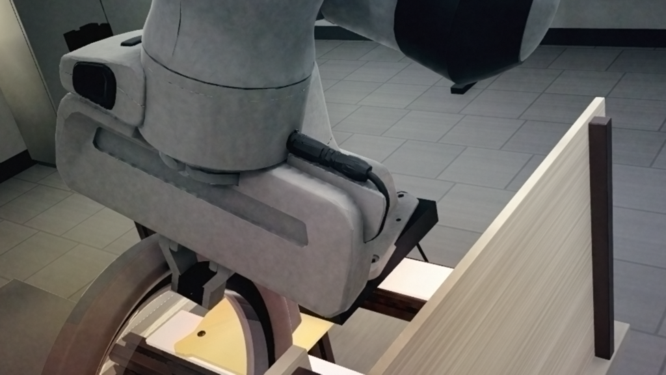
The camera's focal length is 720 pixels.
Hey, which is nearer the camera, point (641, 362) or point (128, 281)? point (128, 281)
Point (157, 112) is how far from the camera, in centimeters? 35.0
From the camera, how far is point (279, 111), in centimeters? 35.2
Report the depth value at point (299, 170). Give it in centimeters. 37.4
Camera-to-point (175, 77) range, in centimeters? 33.5
